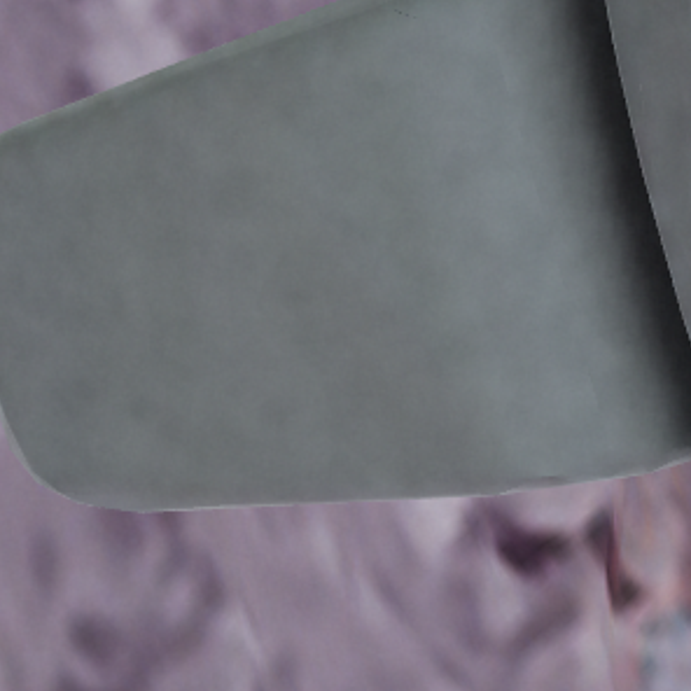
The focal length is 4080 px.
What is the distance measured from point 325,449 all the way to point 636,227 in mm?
36

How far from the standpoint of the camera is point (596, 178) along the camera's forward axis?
1.223 ft

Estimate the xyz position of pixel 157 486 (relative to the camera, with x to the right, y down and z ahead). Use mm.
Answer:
(-18, 14, 393)

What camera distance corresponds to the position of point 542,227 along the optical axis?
0.37 m

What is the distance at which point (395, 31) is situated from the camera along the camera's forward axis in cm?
36.9

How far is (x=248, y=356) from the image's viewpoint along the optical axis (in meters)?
0.38

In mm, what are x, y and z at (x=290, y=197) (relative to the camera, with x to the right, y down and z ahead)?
(-5, -14, 377)

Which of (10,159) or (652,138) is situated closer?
(652,138)

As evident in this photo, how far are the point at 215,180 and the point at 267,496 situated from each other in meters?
0.03

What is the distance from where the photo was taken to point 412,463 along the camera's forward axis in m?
0.38

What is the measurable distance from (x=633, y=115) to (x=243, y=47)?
3.8 cm

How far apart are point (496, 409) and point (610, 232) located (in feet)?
0.06

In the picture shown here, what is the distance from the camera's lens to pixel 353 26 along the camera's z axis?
37.1 centimetres

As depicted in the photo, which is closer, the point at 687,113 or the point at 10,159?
the point at 687,113

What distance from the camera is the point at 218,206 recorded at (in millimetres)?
381

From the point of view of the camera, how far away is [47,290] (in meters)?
0.39

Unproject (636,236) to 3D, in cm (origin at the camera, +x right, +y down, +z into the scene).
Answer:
(2.7, -1.0, 37.5)

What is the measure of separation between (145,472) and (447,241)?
4.2cm

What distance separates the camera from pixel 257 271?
0.38 meters
